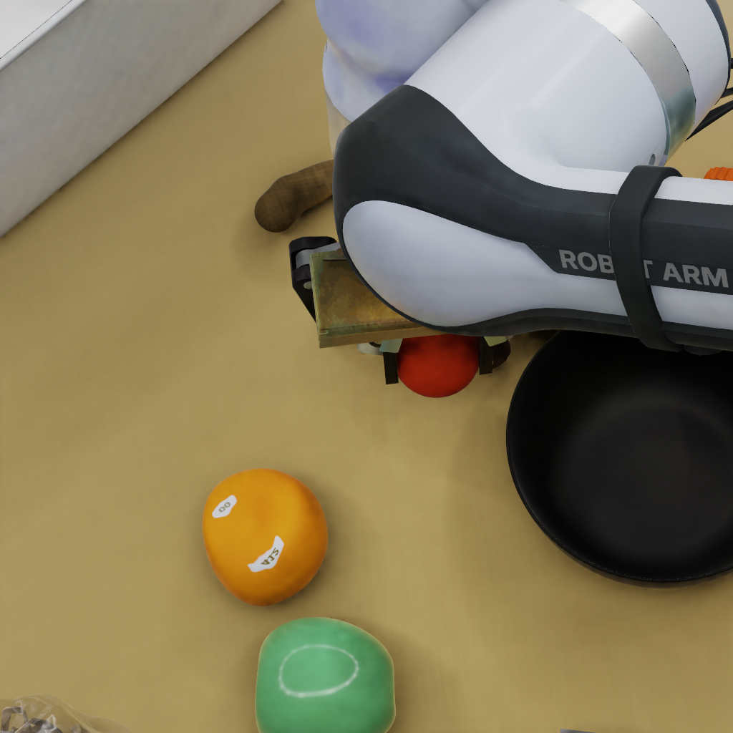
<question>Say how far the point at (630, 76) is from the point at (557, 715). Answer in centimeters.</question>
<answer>Roughly 47.3 centimetres</answer>
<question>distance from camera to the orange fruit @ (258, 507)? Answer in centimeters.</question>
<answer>Roughly 115.3 centimetres</answer>
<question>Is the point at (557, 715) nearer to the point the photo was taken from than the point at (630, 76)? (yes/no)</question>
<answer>No</answer>
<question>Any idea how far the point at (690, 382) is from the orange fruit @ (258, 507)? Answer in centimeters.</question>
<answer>Roughly 26.3 centimetres</answer>
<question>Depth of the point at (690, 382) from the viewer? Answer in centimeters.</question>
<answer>Roughly 120.7 centimetres</answer>
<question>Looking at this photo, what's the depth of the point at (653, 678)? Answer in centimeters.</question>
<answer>Roughly 115.1 centimetres</answer>
